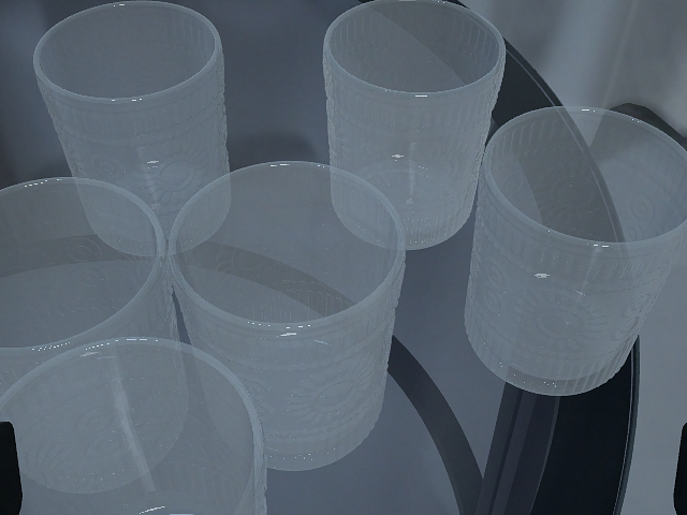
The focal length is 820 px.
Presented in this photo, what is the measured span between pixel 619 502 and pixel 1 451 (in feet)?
0.838

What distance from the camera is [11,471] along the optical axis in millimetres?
121

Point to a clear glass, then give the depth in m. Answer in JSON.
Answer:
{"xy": [566, 289], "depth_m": 0.290}

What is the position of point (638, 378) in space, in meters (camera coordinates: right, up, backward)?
(0.126, -0.052, -0.352)

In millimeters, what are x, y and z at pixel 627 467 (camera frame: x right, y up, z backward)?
(111, -82, -322)

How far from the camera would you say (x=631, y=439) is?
0.331 meters

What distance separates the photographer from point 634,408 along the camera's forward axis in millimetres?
341

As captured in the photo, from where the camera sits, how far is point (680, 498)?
0.404 ft

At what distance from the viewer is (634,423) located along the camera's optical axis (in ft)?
1.103

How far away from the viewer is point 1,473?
0.387 ft

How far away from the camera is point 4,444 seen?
0.119 meters

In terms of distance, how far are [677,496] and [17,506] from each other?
3.91 inches

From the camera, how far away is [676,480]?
124 millimetres
